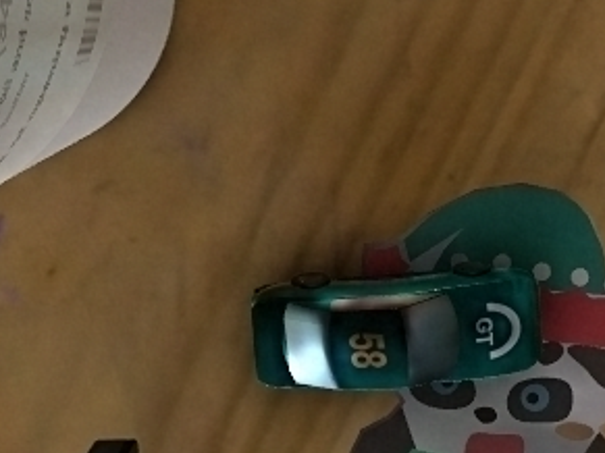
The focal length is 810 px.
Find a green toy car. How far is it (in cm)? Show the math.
Position in the image: (408, 335)
Edge pixels: (253, 337), (542, 318)
Size in pixels = √((542 − 253)² + (337 − 318)²) = 290 px
Actual size ≈ 6.9 cm
Depth = focal length × actual size ÷ size in pixels = 810 × 6.9 ÷ 290 = 19.3 cm
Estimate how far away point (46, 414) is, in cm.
20.9
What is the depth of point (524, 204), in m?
0.204
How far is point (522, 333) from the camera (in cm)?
19.4
